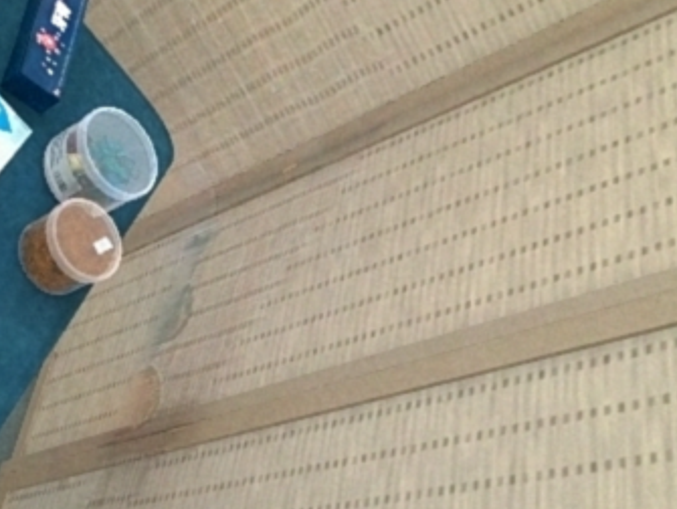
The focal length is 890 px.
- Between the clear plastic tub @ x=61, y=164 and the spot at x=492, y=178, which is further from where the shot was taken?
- The spot at x=492, y=178.
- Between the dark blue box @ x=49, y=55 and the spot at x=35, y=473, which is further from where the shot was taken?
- The spot at x=35, y=473.
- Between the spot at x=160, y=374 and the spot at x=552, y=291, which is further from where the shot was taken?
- The spot at x=160, y=374.
